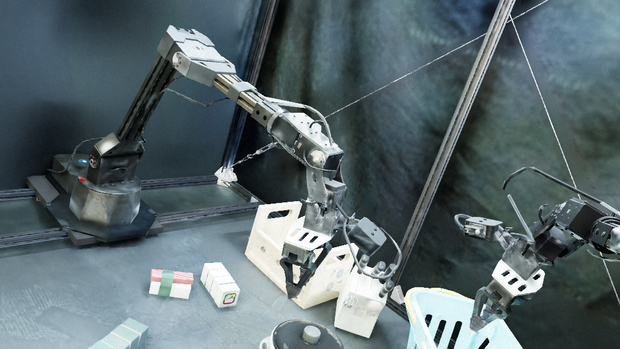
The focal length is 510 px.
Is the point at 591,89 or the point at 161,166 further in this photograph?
the point at 161,166

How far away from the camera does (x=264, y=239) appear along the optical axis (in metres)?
1.084

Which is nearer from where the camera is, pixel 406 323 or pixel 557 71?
pixel 557 71

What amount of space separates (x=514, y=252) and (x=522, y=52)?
38.0 cm

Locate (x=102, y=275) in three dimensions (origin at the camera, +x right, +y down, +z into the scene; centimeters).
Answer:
(-37.4, 18.3, 92.1)

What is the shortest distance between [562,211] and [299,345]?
429 mm

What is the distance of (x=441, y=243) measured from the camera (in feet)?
3.443

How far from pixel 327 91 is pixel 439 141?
1.033ft

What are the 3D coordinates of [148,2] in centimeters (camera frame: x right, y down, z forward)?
(-35.7, -37.9, 112.4)

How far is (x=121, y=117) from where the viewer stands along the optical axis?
119.5cm

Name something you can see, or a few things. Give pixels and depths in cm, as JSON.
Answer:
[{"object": "white block", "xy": [232, 290], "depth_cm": 93.6}, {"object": "pale teal block", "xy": [108, 340], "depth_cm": 73.3}]

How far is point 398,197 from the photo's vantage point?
1110mm

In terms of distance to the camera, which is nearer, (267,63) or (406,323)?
(406,323)

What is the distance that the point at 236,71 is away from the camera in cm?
135.1

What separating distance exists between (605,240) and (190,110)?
98.2cm

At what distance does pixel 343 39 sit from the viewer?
118.0 centimetres

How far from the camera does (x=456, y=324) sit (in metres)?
1.038

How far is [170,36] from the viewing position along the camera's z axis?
84.0 centimetres
